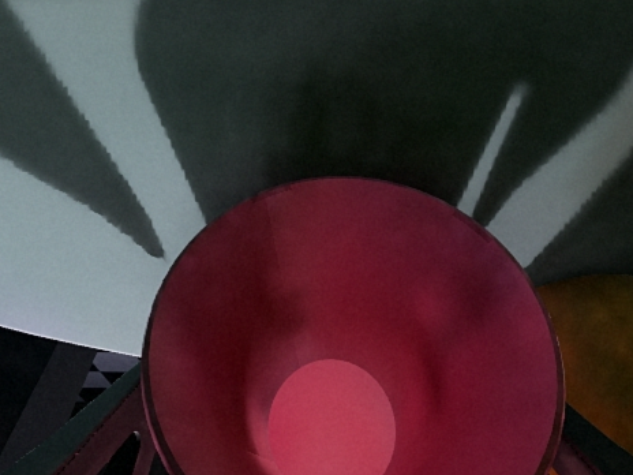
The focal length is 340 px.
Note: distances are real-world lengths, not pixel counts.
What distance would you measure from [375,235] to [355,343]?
67 mm

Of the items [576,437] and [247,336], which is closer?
[576,437]

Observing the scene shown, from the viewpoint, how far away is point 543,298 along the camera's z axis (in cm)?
12.4

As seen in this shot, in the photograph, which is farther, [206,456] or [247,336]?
[247,336]

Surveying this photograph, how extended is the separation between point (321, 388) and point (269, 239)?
9.2 cm

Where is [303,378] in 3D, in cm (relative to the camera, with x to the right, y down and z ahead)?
(-0.6, 6.6, 15.8)

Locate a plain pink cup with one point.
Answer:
(457,380)

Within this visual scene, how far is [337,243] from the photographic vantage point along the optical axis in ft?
0.34

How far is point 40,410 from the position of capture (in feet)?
0.71

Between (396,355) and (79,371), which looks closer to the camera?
(396,355)

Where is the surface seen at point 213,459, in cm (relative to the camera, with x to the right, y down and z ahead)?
(-1.9, 4.2, 6.4)

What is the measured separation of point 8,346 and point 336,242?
255 mm

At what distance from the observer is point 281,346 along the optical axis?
0.448 ft

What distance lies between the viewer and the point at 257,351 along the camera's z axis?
121mm

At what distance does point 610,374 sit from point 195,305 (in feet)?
0.41

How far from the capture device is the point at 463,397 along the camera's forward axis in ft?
0.29

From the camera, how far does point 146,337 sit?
61 mm

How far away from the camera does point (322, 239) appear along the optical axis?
0.10m
